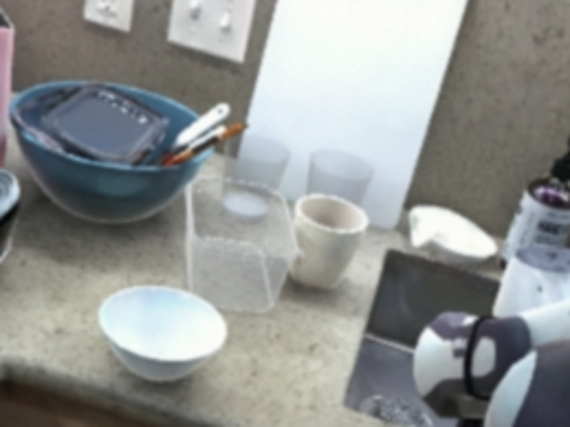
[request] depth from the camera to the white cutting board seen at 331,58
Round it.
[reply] About 1.4m.
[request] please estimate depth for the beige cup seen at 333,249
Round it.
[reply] Maybe 1.2m.
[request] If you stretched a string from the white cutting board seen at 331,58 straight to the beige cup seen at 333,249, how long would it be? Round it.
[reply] About 0.3m.
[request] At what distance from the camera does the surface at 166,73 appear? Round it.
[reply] Maybe 1.5m.
